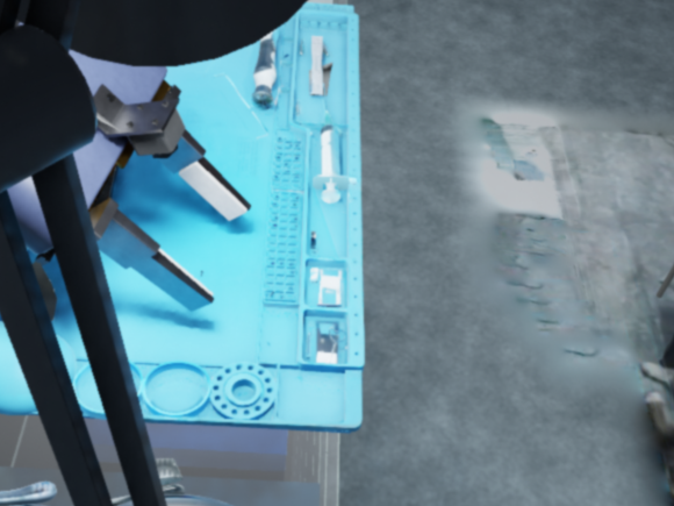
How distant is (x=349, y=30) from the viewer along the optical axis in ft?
2.479

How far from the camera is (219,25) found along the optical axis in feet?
0.944

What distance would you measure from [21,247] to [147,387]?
1.034 ft

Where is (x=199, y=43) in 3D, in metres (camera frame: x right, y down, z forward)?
(-0.047, -0.071, 0.290)

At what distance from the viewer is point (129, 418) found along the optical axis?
0.847ft

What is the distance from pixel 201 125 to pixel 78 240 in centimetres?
46.4

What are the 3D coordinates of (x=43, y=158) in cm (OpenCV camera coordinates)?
(-6.4, -2.1, 18.7)

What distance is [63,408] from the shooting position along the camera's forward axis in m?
0.235

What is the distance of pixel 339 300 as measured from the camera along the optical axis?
56.1 cm

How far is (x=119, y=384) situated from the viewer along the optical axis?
24.9cm

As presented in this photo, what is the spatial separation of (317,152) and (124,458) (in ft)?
1.362

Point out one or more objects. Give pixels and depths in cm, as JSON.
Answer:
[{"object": "syringe", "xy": [336, 184], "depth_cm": 62.4}, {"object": "light grey flat strip", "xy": [318, 87], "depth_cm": 70.0}]

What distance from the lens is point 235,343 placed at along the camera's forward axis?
53.3 cm

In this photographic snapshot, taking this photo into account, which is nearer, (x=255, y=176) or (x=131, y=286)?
(x=131, y=286)

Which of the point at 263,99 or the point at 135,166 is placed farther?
the point at 263,99

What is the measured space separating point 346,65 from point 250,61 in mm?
82

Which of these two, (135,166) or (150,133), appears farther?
(135,166)

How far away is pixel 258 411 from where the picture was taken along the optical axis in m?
0.498
